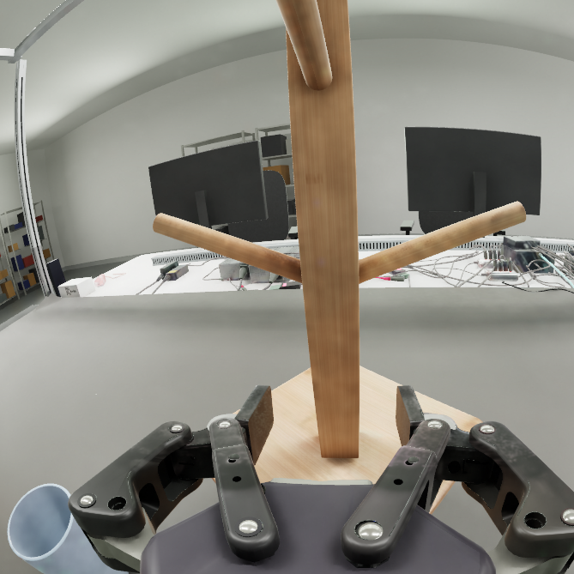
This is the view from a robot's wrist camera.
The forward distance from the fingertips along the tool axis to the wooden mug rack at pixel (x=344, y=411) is 1 cm.
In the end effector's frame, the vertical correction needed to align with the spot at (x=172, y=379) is 13 cm down.
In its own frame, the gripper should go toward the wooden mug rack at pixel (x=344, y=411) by 0 cm to the right and 1 cm down.
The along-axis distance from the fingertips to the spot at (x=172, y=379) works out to 29 cm.
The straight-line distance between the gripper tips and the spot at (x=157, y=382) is 45 cm.
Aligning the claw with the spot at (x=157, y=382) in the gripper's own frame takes 32 cm to the left and 13 cm down.
